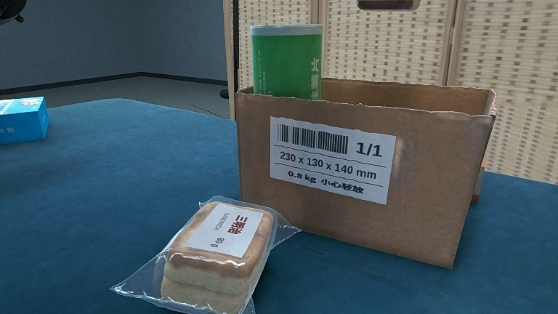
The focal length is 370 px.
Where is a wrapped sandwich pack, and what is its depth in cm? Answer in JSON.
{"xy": [217, 255], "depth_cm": 26.1}
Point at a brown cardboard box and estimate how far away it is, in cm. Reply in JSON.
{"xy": [415, 206], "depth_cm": 33.0}
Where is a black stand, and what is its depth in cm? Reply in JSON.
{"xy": [236, 11], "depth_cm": 134.8}
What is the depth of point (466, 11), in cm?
100.1
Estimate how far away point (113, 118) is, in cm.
87.4
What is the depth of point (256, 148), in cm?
39.3
